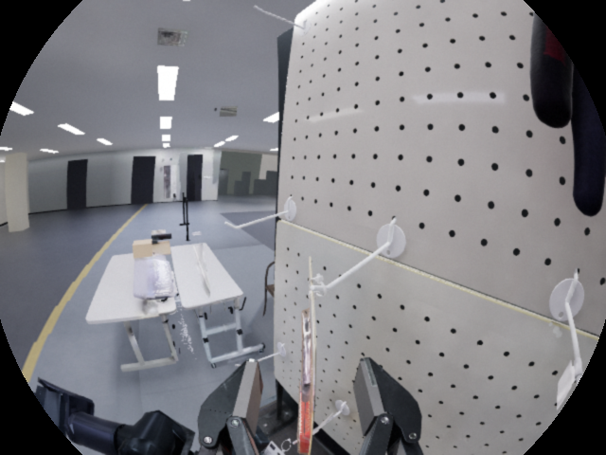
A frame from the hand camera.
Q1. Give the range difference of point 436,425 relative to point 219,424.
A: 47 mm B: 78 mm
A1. B

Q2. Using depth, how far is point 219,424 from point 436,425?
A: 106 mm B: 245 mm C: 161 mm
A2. B

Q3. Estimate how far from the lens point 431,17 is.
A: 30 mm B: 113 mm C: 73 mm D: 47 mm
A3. B

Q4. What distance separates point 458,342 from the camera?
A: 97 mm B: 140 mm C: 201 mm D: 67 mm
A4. B

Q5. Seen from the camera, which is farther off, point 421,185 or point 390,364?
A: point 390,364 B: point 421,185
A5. A

